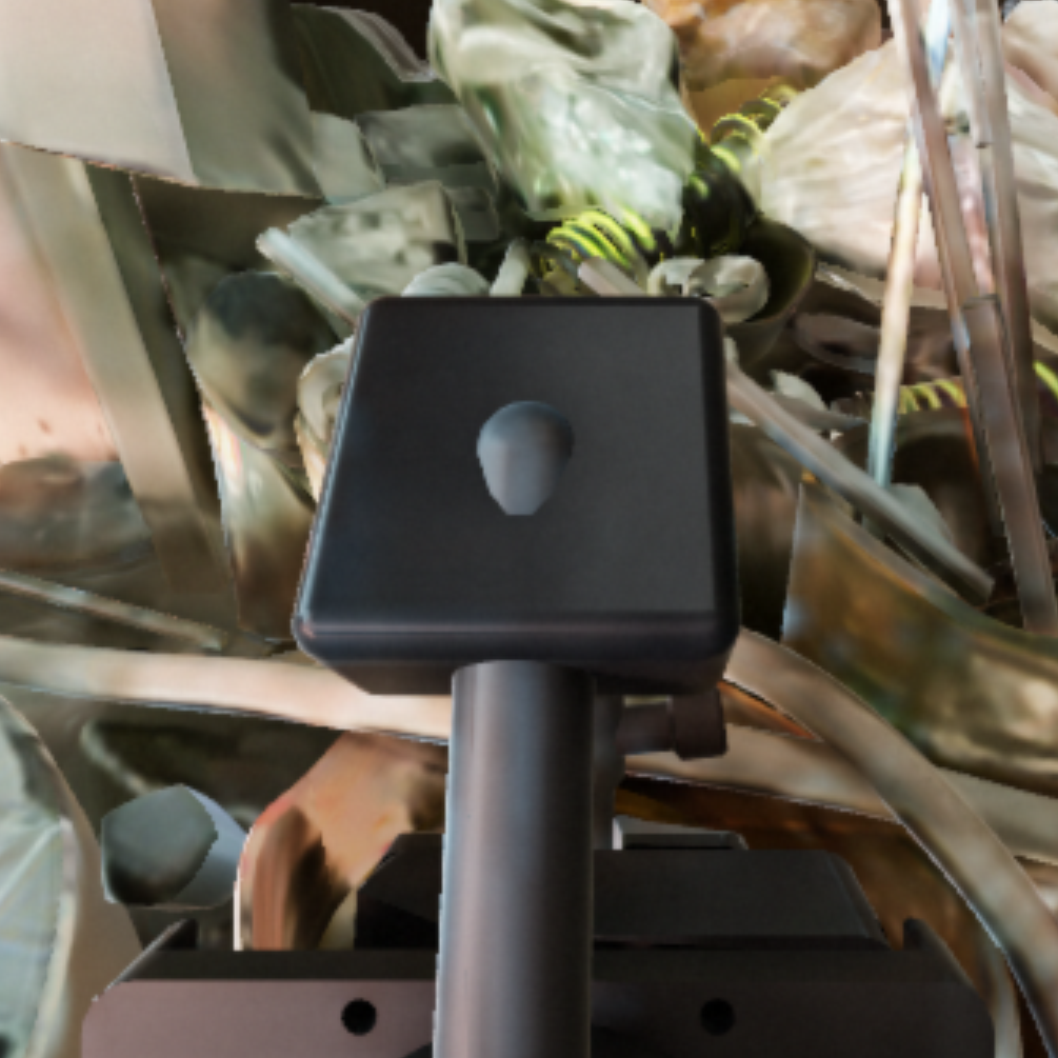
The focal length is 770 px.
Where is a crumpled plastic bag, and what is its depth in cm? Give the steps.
Location: (529, 45)
Edge pixels: (442, 81), (700, 133)
Size in the image = √((700 − 442)² + (133 − 81)²) = 263 px
True size ≈ 12.6 cm
Depth = focal length × true size ÷ size in the image = 770 × 12.6 ÷ 263 = 36.9 cm
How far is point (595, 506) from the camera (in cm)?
7.4
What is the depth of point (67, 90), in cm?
29.6
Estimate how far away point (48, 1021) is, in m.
0.208
